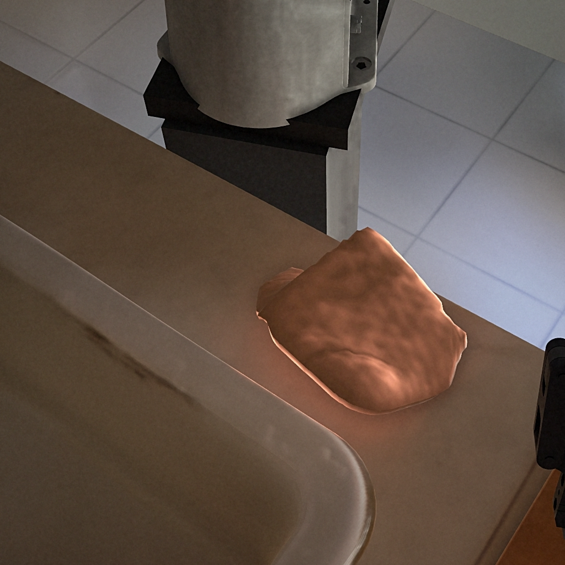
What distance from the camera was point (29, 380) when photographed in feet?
2.200

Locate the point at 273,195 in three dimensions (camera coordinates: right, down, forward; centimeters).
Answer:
(-0.8, -7.5, 74.3)

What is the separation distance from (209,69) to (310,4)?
9.5 centimetres

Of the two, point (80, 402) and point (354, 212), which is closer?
point (80, 402)

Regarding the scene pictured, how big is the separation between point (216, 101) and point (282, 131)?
0.058 meters

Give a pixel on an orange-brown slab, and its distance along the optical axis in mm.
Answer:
(358, 350), 537 mm

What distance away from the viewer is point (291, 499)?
19.87 inches

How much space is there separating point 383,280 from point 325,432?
107 millimetres

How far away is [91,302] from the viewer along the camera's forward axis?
22.03 inches

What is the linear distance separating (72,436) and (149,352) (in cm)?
16.5

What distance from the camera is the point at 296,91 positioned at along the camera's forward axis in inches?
26.08

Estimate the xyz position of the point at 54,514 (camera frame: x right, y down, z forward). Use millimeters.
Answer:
(-167, 170, 632)

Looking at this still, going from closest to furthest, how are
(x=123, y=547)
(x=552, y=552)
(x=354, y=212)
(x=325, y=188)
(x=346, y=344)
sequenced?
(x=552, y=552)
(x=346, y=344)
(x=123, y=547)
(x=325, y=188)
(x=354, y=212)

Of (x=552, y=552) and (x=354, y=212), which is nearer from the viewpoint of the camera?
(x=552, y=552)

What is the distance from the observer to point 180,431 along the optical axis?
0.550 meters

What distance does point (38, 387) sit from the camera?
2.189 ft

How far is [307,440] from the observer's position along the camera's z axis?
505 mm

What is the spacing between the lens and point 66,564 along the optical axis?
611 millimetres
